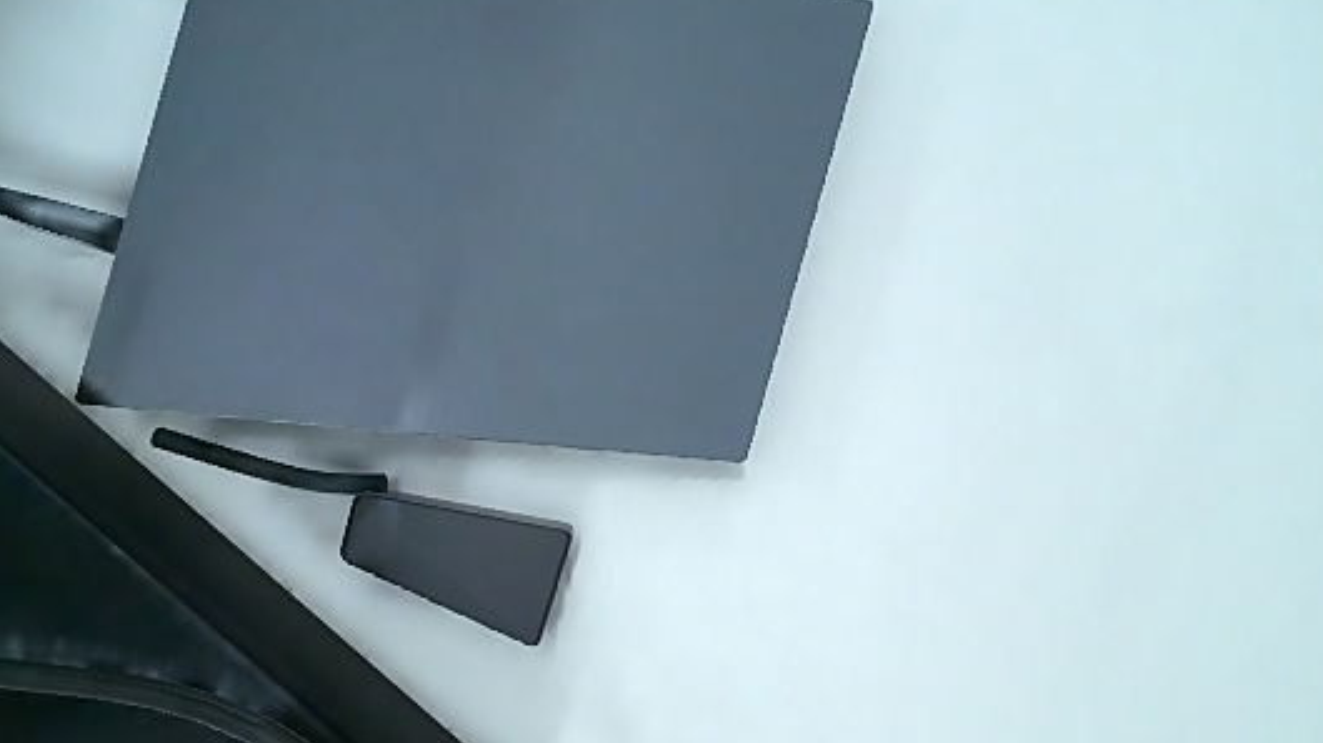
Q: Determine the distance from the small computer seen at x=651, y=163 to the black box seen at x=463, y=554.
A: approximately 116 mm
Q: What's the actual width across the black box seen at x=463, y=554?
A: approximately 28 mm
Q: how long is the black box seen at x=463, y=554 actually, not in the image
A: approximately 58 mm
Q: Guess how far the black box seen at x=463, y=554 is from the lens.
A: approximately 177 mm
